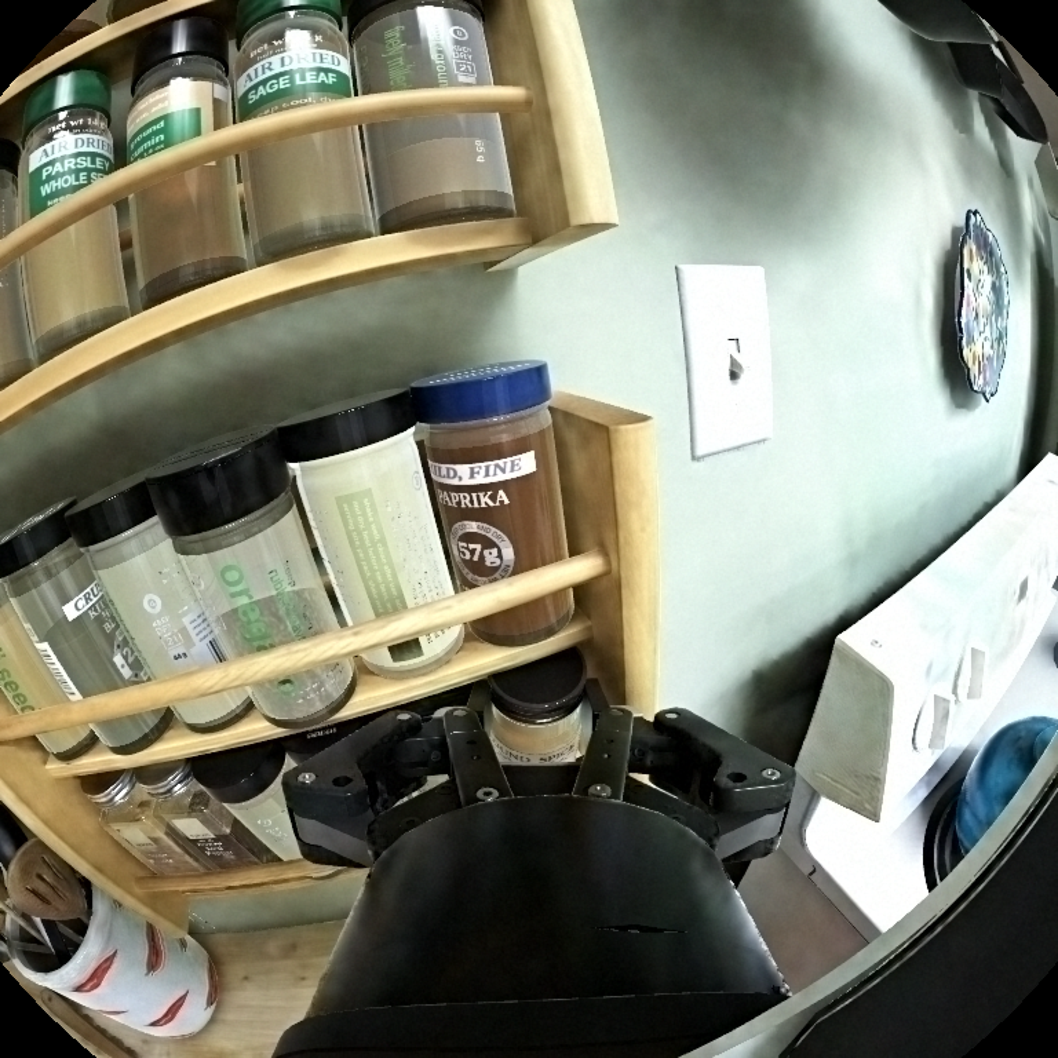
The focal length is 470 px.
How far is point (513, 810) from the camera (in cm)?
6.3
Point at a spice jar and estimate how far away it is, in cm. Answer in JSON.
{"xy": [383, 488], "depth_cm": 14.9}
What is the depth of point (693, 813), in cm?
9.3
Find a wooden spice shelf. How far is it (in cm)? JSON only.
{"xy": [540, 150], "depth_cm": 11.0}
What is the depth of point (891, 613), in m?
0.27
